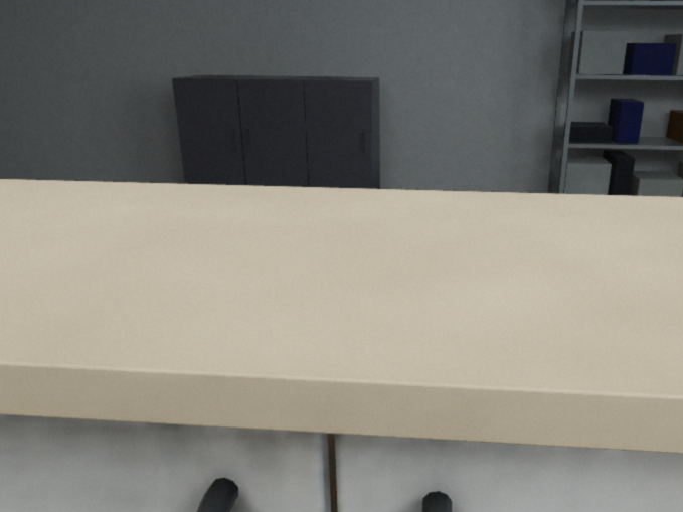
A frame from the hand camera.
What depth does the camera see the spot at [49, 505] at, in centimeters? Format: JSON -> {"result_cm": 16.2}
What depth does the camera see the spot at [33, 466] at, in centimeters? Format: JSON -> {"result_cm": 15.8}
What depth does the camera see the spot at [181, 383] at, in centimeters? Format: JSON -> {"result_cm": 8.4}
What depth does the camera see the spot at [53, 245] at, in centimeters? Format: JSON -> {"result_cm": 13.8}
What depth does the camera see the spot at [106, 290] at, in centimeters? Format: JSON -> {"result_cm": 11.3}
What depth does the camera see the spot at [277, 439] at, in centimeters? Format: JSON -> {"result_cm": 14.2}
Give an estimate of the distance between the spot at [49, 505] and the spot at [53, 245]. [centimeters] Format: JSON -> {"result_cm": 7.2}
